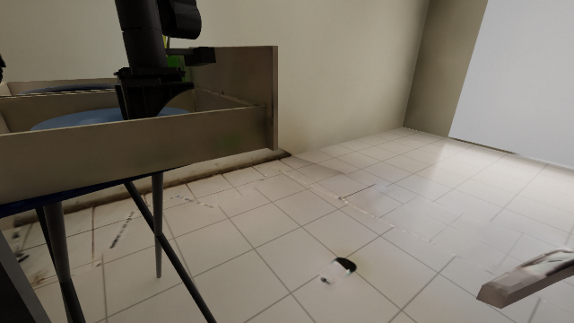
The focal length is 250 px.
What is the distance between the camera and the spot at pixel [271, 83]?
(A) 20.6 cm
(B) 42.7 cm
-> B
Under 84 cm from the camera, the spot at pixel [164, 143]?
(A) No
(B) Yes
-> B
Estimate depth: the spot at pixel [170, 79].
(A) 43.3 cm
(B) 61.9 cm
(C) 30.3 cm
-> A
depth from camera for the spot at pixel [245, 150]
(A) 88.5 cm
(B) 46.0 cm
-> B
Say the depth of the spot at pixel [21, 179].
(A) 45.1 cm
(B) 29.5 cm
(C) 68.9 cm
-> B
depth of the spot at pixel [50, 222]
(A) 74.8 cm
(B) 43.2 cm
-> B
How far off is the spot at pixel [43, 124] from whoever took this picture?
(A) 44.7 cm
(B) 26.7 cm
(C) 74.8 cm
-> A
For the log: distance between the spot at pixel [245, 150] and the spot at pixel [164, 143]?
(A) 9.7 cm
(B) 13.8 cm
-> B
